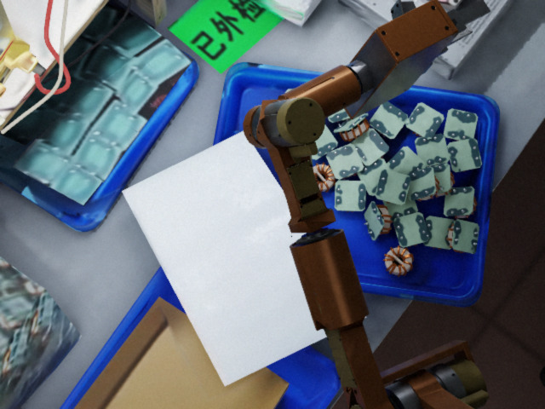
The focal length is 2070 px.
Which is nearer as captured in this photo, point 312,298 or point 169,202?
point 312,298

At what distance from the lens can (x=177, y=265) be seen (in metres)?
2.378

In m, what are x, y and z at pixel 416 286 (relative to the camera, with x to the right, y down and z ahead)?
(0.168, 0.096, 2.411)

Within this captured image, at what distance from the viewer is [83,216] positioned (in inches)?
95.69

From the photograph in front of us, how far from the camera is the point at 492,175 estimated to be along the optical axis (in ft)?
7.971

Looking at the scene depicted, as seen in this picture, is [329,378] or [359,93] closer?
[359,93]

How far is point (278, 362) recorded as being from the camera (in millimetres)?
2402

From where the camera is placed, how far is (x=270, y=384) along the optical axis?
92.49 inches

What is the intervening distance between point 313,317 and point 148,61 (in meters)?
0.439

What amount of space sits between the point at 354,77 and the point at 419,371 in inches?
12.58

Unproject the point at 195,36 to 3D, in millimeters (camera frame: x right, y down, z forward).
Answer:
(-92, -201, 2482)

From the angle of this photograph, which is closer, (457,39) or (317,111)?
(317,111)

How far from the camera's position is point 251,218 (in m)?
2.402

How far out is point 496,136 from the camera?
2.442 meters

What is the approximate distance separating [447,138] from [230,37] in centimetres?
28.6

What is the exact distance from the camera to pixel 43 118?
2.424 metres

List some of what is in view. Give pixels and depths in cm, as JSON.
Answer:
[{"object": "green label card", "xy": [207, 31], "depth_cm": 248.3}, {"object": "teal square component", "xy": [110, 88], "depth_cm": 243.3}, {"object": "coil", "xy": [466, 128], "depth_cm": 244.7}]

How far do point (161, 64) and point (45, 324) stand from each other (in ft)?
1.106
